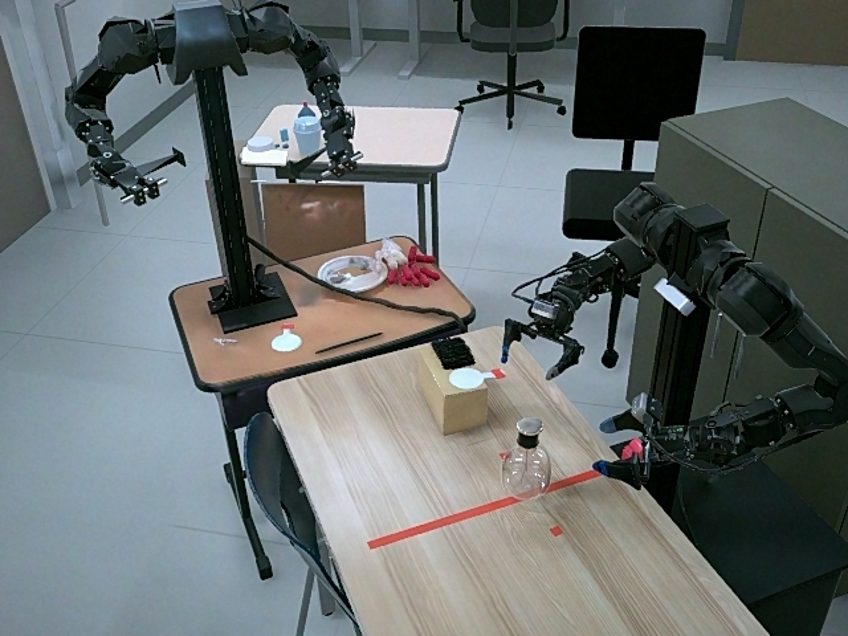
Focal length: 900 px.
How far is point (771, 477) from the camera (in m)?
2.057
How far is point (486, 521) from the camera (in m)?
1.673
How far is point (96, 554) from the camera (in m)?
2.578
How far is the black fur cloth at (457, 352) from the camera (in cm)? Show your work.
True size ≈ 7.5 cm
Edges: (437, 357), (470, 349)
Apparent size = √((470 - 437)² + (357 - 349)²) = 34 px
Depth = focal length · true size / apparent size = 900 · 7.5 / 34 = 198.5 cm
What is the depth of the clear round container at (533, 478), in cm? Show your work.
True size ≈ 10.0 cm
Edges: (526, 449), (526, 500)
Apparent size = 500 - 449 = 51 px
Depth = focal length · true size / apparent size = 900 · 10.0 / 51 = 176.5 cm
